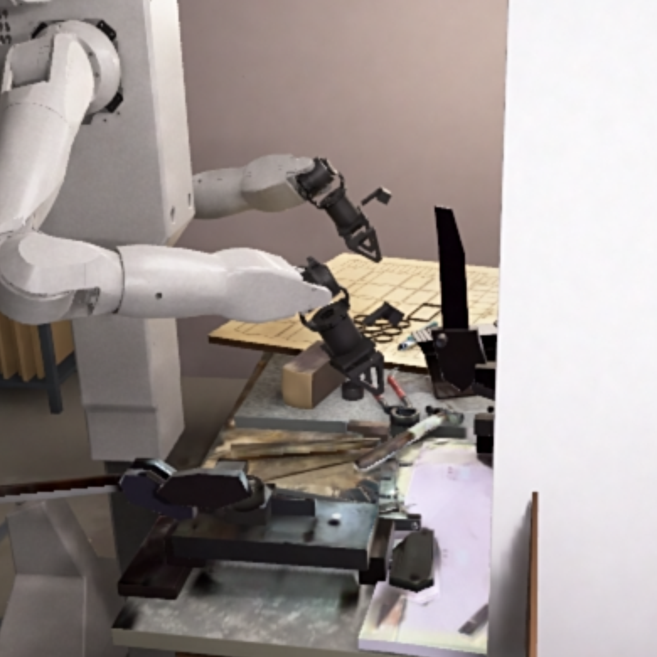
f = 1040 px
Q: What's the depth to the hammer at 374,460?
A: 1.71 meters
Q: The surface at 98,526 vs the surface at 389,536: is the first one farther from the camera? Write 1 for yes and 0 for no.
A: 1
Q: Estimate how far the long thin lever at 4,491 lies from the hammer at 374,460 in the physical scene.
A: 0.59 meters
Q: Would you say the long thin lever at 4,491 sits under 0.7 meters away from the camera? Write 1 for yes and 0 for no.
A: 0
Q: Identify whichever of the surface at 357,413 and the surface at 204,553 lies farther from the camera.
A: the surface at 357,413
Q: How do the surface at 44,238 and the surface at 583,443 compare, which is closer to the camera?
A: the surface at 583,443
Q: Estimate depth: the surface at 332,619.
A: 1.33 meters
